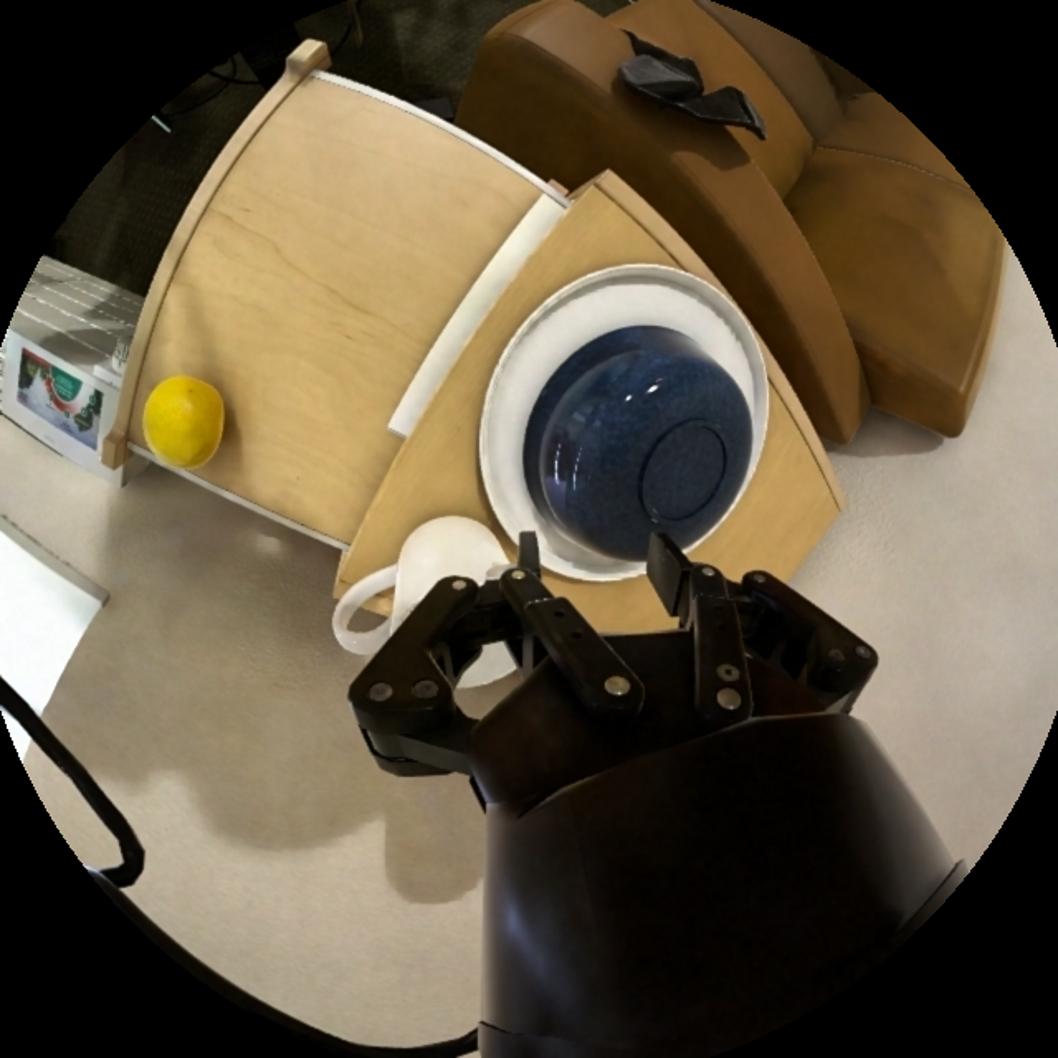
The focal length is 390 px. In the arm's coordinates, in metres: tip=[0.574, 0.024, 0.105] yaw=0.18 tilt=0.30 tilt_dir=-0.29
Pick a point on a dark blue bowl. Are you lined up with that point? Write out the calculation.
Dark blue bowl: at (648, 467)
Spot straight below the gripper: (524, 460)
Gap right in the image: about 0.059 m
Gap up in the image: about 0.014 m
Image right, in the arm's axes = (cos(yaw), sin(yaw)) = (cos(0.18), sin(0.18)) = (0.984, 0.179)
Image up, in the arm's axes = (-sin(yaw), cos(yaw)) = (-0.179, 0.984)
Move = gap right * image right + gap up * image up = 0.059 * (0.984, 0.179) + 0.014 * (-0.179, 0.984) = (0.056, 0.024) m
Target = tip + move = (0.574, 0.024) + (0.056, 0.024) = (0.630, 0.048) m
Distance to move = sqrt(0.056^2 + 0.024^2) = 0.061 m
Lined up (within 0.02 m)? 0.061 >= 0.02, so no
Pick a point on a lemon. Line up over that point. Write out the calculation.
Lemon: at (195, 433)
Spot straight below the gripper: (524, 460)
Gap right in the image: about -0.227 m
Gap up in the image: about 0.053 m
Image right, in the arm's axes = (cos(yaw), sin(yaw)) = (cos(0.18), sin(0.18)) = (0.984, 0.179)
Image up, in the arm's axes = (-sin(yaw), cos(yaw)) = (-0.179, 0.984)
Move = gap right * image right + gap up * image up = -0.227 * (0.984, 0.179) + 0.053 * (-0.179, 0.984) = (-0.233, 0.012) m
Target = tip + move = (0.574, 0.024) + (-0.233, 0.012) = (0.341, 0.036) m
Distance to move = sqrt((-0.233)^2 + 0.012^2) = 0.233 m
Lined up before moving (within 0.02 m)? 0.233 >= 0.02, so no
